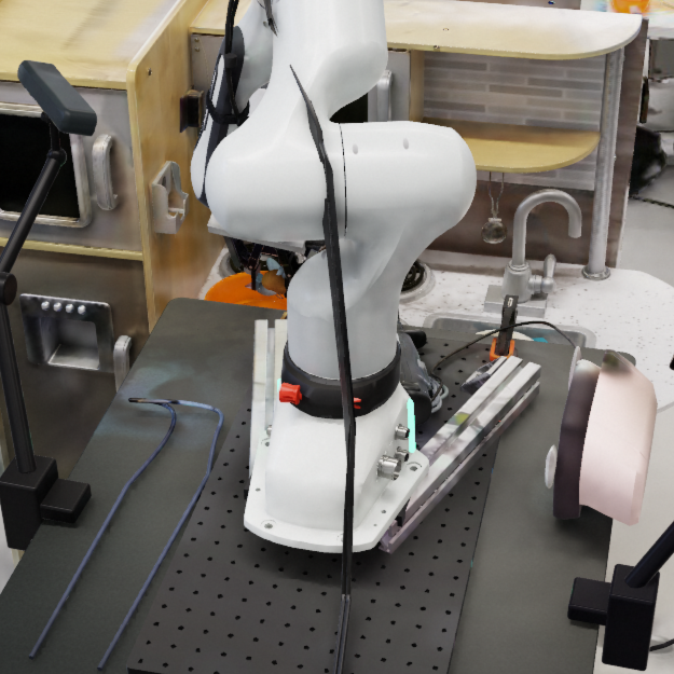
What is the distance between the camera and the hanging utensil near (x=491, y=228)? Answer in a sentence. The distance from the camera to the hanging utensil near (x=491, y=228) is 2.4 metres.
How much distance lies between the hanging utensil near (x=491, y=228) and the pale pink rounded block near (x=602, y=411), point to point? Answer in a sentence. The hanging utensil near (x=491, y=228) and the pale pink rounded block near (x=602, y=411) are 0.9 metres apart.
Of the pale pink rounded block near (x=602, y=411) and the tap lever near (x=540, y=282), which is a longer way from the camera? Answer in a sentence. Of the pale pink rounded block near (x=602, y=411) and the tap lever near (x=540, y=282), the more remote from the camera is the tap lever.
How far does the spot at (x=111, y=545) sit from the tap spout near (x=527, y=206)? Answer in a sentence. Measured point to point, the tap spout near (x=527, y=206) and the spot at (x=111, y=545) are 0.9 metres apart.
